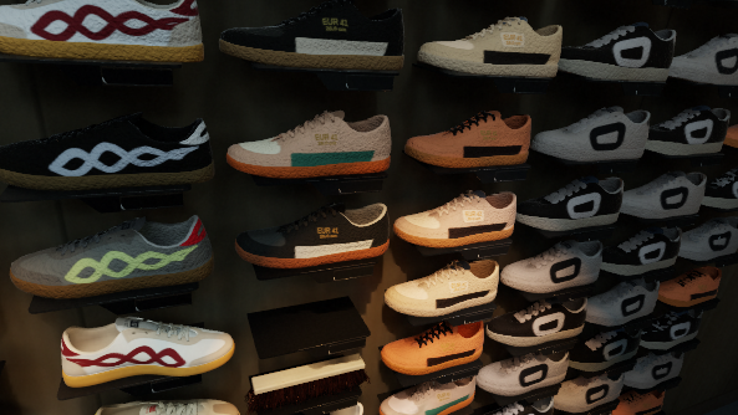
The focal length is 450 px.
Distance, the white sneaker located at (x=107, y=353) to the display shoe located at (x=35, y=163)?
The distance is about 0.306 m.
Range to the display shoe located at (x=35, y=163)?
The display shoe located at (x=35, y=163) sits about 0.559 m away.
how far away is point (x=548, y=339) from point (x=642, y=264)
Looks like 0.321 m.
